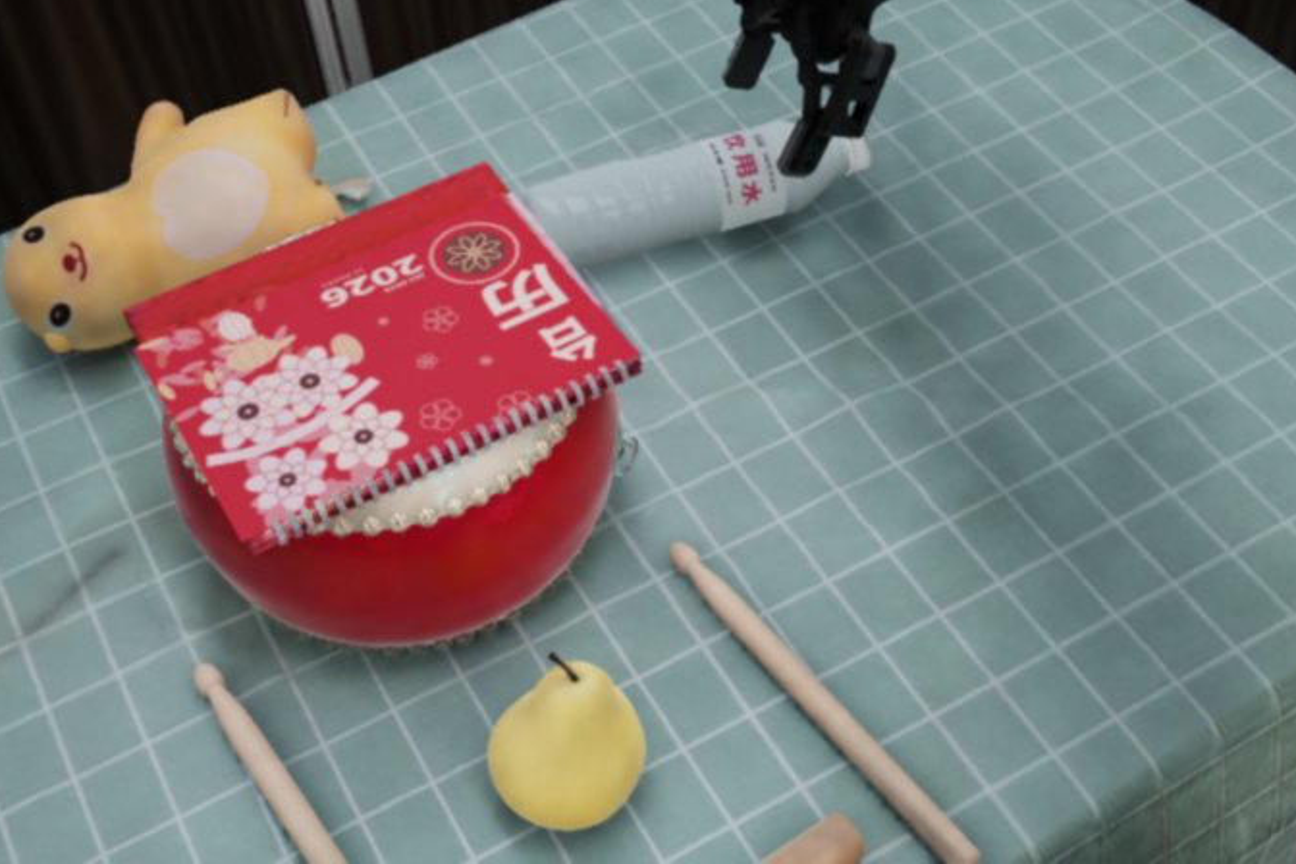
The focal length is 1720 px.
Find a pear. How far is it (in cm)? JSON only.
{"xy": [566, 768], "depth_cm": 80.7}
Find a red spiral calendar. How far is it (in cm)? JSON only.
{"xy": [504, 326], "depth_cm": 87.2}
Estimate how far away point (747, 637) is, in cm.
90.3
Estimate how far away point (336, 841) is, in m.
0.852
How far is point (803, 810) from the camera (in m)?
0.850
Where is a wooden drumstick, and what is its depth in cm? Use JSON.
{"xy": [901, 787], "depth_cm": 83.8}
